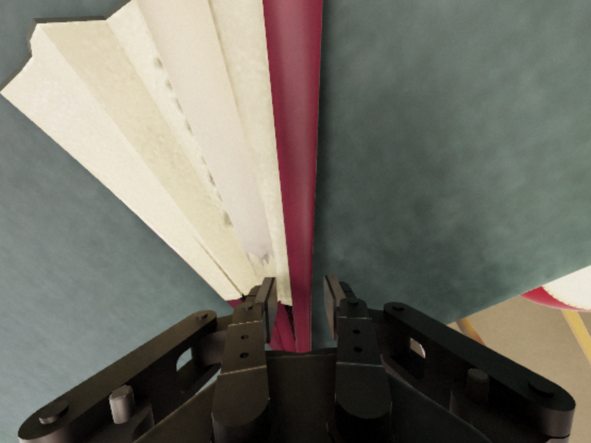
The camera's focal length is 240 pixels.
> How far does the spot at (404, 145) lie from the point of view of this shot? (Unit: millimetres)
145 mm
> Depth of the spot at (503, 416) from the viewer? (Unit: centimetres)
5.8 cm
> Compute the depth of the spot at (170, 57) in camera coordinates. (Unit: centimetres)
11.5 cm
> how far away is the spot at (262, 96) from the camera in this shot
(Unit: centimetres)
13.7 cm
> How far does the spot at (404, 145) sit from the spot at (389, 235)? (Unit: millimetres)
59 mm
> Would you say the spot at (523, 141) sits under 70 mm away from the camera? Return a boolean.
false
